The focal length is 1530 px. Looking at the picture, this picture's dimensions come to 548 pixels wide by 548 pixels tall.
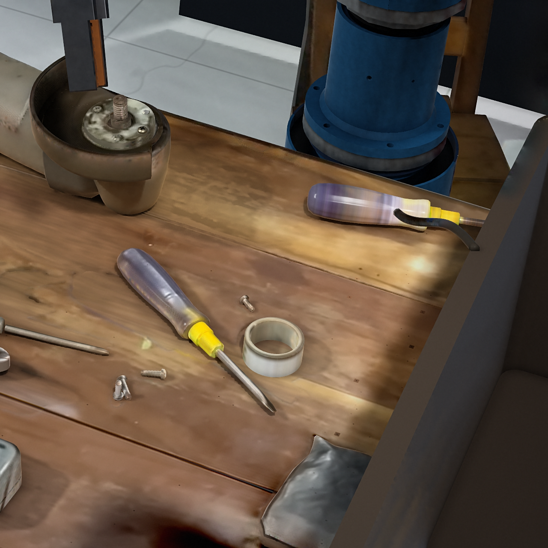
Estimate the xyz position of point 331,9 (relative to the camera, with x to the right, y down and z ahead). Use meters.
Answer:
(0.075, -0.349, 2.016)

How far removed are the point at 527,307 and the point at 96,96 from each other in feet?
1.136

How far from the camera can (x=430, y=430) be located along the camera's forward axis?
754 mm

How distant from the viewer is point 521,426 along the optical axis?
38.34 inches

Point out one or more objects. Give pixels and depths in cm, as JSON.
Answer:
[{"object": "purple screwdriver", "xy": [150, 276], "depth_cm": 103.0}, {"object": "off-white ring", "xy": [294, 340], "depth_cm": 101.1}]

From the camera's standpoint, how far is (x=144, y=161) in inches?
40.21

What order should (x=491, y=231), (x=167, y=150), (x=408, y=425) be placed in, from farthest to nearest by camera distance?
(x=167, y=150), (x=491, y=231), (x=408, y=425)

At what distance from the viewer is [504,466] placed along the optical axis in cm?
94.6

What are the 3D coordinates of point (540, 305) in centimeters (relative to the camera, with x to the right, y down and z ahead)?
(17.1, 2.0, 98.1)

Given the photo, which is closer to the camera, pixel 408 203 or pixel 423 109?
pixel 408 203

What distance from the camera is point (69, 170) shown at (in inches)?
40.78

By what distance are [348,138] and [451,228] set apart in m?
0.534

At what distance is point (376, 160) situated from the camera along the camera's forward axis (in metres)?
1.363

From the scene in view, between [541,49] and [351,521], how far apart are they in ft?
6.637

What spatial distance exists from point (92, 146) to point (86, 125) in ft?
0.060

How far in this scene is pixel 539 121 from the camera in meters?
0.906

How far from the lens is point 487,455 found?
95.1 cm

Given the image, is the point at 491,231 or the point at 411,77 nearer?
the point at 491,231
